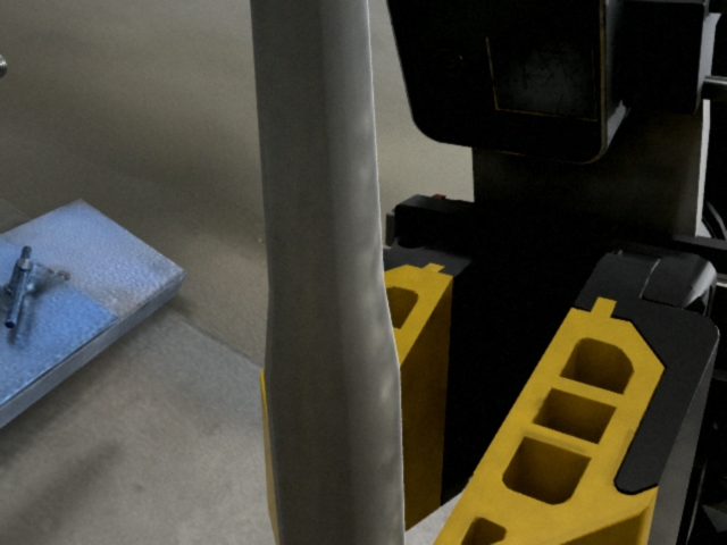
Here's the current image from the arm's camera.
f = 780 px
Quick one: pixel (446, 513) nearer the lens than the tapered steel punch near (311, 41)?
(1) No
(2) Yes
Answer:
(1)
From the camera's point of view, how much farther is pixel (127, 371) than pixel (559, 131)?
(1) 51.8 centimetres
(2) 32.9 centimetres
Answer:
(2)
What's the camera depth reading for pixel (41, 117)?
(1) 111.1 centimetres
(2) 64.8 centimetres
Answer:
(2)
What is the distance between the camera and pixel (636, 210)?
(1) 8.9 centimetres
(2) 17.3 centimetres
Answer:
(2)
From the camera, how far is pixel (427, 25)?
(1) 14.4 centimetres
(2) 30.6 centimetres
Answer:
(1)
